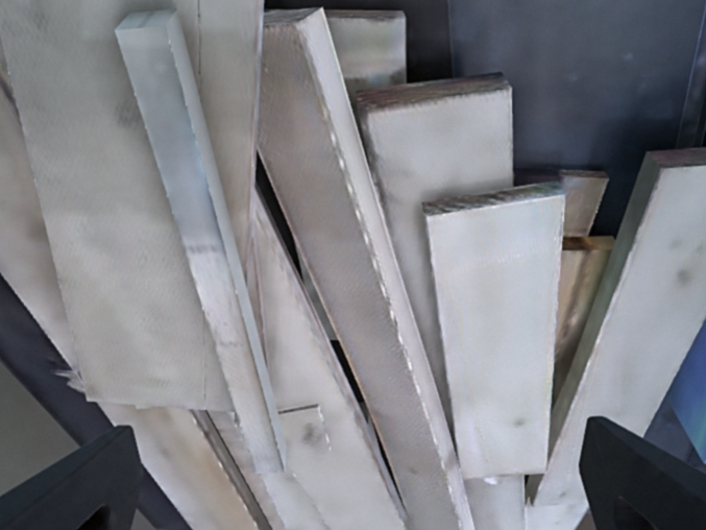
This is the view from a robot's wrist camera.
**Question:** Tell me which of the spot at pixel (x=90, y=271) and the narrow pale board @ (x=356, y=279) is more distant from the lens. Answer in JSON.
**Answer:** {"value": "narrow pale board @ (x=356, y=279)"}

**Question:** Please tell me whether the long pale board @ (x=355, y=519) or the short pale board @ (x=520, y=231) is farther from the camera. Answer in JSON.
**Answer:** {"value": "long pale board"}

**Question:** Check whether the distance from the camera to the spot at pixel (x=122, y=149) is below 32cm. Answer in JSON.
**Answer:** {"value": true}

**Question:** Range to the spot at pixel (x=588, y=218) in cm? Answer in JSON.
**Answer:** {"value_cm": 31.8}

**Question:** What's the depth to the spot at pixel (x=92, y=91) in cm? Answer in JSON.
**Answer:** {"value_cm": 18.5}

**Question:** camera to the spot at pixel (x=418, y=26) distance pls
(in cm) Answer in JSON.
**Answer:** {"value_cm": 25.4}

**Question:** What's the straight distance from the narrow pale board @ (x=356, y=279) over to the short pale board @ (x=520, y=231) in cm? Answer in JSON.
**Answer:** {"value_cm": 8.3}

